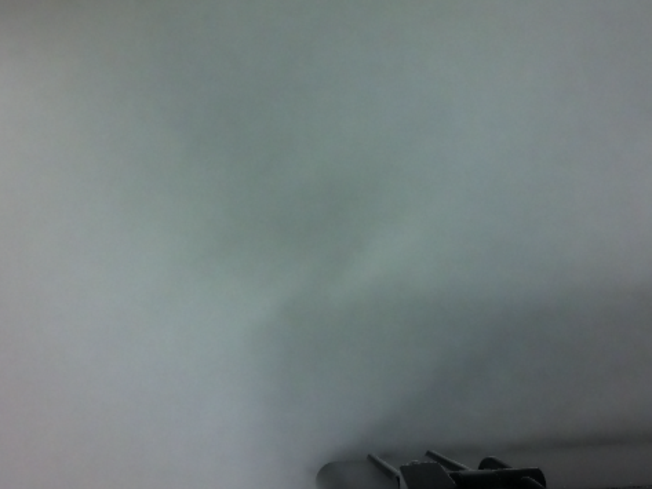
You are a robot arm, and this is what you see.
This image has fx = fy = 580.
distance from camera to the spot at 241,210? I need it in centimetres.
29.4 cm.
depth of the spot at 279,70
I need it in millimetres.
305 mm.
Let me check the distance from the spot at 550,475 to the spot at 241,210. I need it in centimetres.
18.3 cm.
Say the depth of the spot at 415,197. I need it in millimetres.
310 mm.
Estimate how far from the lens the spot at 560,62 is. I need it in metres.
0.331 m.
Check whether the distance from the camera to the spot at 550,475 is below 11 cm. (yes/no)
No.
